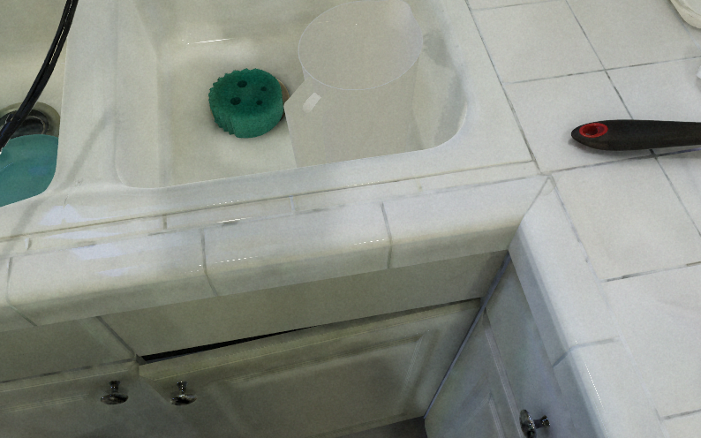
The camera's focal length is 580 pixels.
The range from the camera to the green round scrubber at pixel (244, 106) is 0.78 metres.
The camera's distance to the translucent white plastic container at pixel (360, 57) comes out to 0.70 metres.
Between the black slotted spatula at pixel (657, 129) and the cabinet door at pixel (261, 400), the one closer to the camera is the black slotted spatula.
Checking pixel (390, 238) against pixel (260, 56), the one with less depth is pixel (390, 238).
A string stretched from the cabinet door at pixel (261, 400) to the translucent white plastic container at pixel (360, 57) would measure 0.49 metres.
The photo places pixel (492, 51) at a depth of 0.61 metres.
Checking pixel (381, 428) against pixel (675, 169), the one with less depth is pixel (675, 169).
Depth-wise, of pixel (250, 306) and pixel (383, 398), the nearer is pixel (250, 306).
